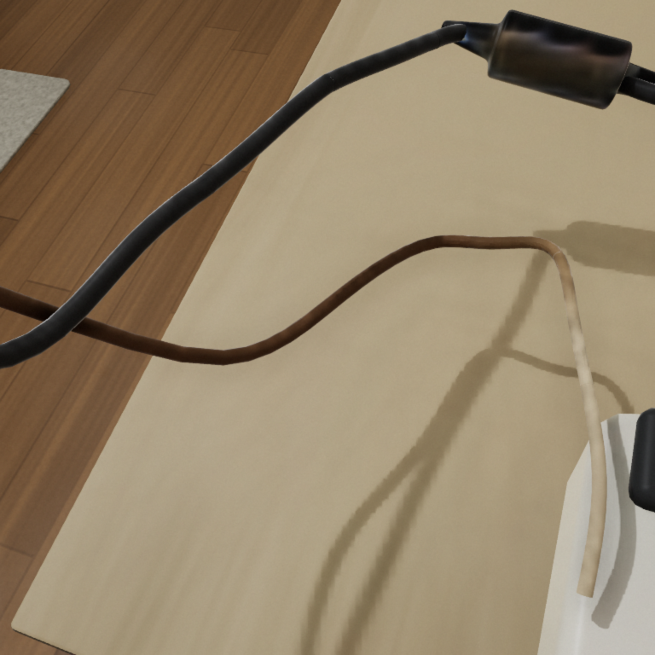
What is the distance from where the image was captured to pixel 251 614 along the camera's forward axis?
150mm

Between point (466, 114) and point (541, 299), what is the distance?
0.077 meters

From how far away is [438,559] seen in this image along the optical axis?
0.501 feet

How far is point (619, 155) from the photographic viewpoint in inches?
8.41

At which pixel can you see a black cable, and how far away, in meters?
[249, 151], 0.125 meters

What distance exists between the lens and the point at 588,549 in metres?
0.112

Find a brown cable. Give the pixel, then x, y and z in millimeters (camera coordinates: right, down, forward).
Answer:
[573,323], at (46, -1, 130)

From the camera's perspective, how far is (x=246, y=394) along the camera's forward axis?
0.180 meters

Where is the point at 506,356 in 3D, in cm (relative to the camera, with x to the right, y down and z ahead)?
(4.6, 0.7, 17.9)

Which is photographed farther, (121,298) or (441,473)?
(121,298)

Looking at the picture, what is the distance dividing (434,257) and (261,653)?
11.2 cm

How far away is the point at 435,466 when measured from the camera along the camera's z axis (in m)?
0.165

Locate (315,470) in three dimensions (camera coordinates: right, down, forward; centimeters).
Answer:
(-0.3, 3.4, 16.7)

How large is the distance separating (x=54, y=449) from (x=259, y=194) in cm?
93.0

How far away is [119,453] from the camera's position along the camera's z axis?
0.174 m

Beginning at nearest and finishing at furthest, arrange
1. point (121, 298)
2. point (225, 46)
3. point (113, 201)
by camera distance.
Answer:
point (121, 298) → point (113, 201) → point (225, 46)

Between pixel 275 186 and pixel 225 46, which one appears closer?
pixel 275 186

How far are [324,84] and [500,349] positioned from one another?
0.082 metres

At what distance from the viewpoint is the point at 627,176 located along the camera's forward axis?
209 millimetres
